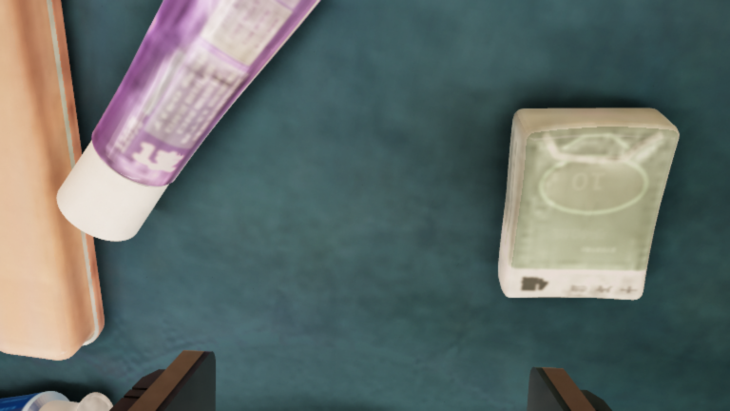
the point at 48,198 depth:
9.3 inches
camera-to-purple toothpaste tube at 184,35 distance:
7.8 inches
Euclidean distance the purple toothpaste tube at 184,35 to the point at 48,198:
3.7 inches
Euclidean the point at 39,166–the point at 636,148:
8.6 inches
